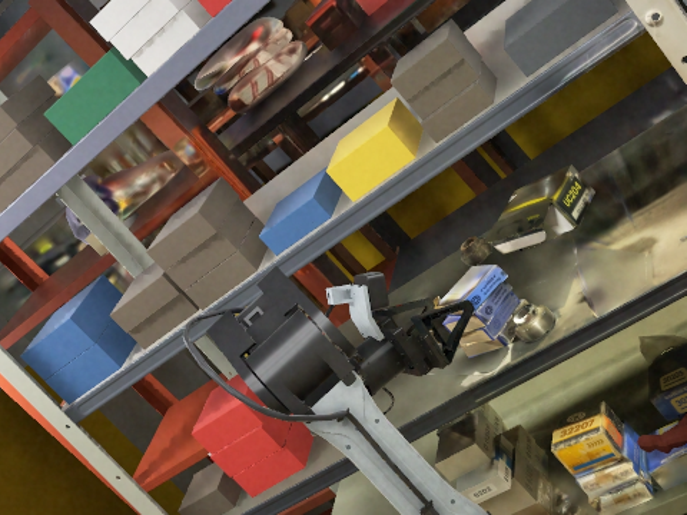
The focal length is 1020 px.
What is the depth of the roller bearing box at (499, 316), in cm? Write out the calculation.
Actual size ≈ 8.2 cm
Edges: (469, 344), (519, 300)
Size in the image = sqrt((519 - 469)^2 + (344 - 300)^2) = 67 px
Distance = focal length * actual size / size in the image = 1020 * 8.2 / 67 = 124.8 cm
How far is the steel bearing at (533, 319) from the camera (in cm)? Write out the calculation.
Actual size ≈ 4.8 cm
Edges: (514, 330), (550, 311)
Size in the image = sqrt((550 - 514)^2 + (330 - 311)^2) = 41 px
Distance = focal length * actual size / size in the image = 1020 * 4.8 / 41 = 119.4 cm
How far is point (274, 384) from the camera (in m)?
0.875
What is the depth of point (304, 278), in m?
2.324
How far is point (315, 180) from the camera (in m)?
1.247
